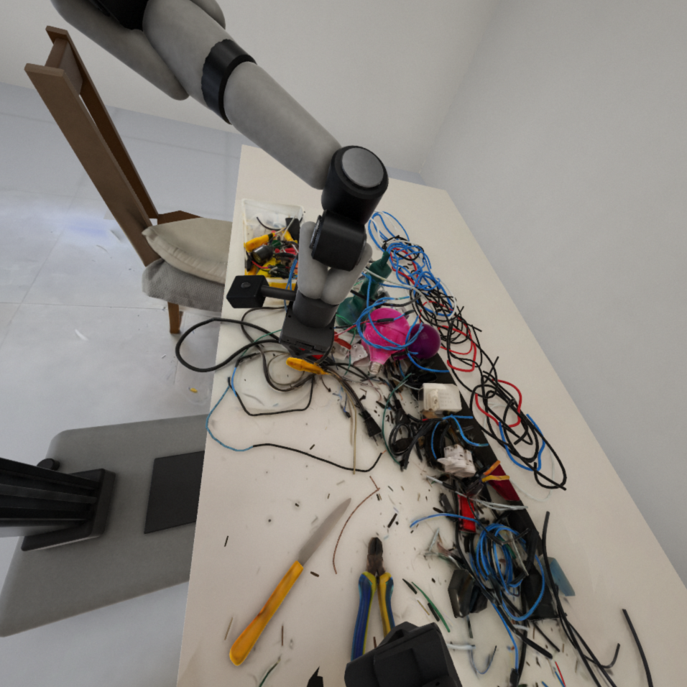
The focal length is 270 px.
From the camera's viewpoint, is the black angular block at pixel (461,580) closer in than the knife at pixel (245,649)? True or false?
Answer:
false
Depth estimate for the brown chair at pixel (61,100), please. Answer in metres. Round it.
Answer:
I'd estimate 0.61 metres.
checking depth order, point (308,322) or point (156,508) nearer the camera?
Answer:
That's point (308,322).
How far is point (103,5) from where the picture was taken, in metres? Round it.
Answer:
Depth: 0.23 metres.
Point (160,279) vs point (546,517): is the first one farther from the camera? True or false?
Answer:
true
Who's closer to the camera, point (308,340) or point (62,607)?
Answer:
Point (308,340) is the nearer one.
